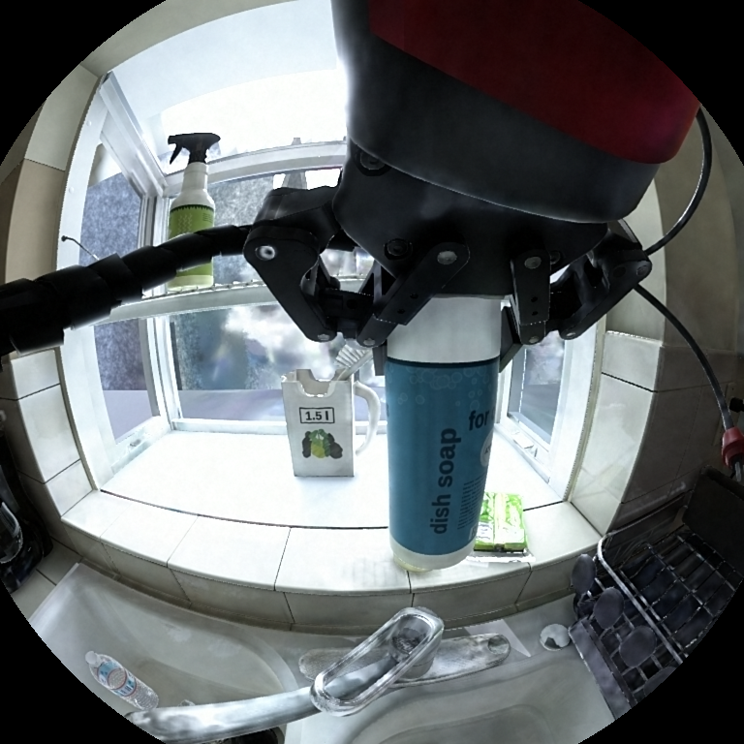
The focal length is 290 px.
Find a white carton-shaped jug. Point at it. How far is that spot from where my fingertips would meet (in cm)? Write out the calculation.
Where the fingertips would meet: at (435, 361), depth: about 16.9 cm
White carton-shaped jug: at (322, 448), depth: about 47.7 cm
Forward = object depth - fingertip depth = 47.7 - 16.9 = 30.8 cm
Right of the fingertips: about -12.1 cm
Down from the fingertips: about 13.4 cm
Straight-line distance = sqrt(forward^2 + right^2 + down^2) = sqrt(30.8^2 + (-12.1)^2 + 13.4^2) = 35.7 cm
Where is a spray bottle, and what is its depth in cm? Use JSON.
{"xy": [195, 203], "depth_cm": 28.7}
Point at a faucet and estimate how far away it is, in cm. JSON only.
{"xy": [460, 652], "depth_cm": 21.9}
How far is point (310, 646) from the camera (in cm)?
24.3
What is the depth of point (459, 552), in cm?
14.8
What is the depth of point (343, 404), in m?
0.46
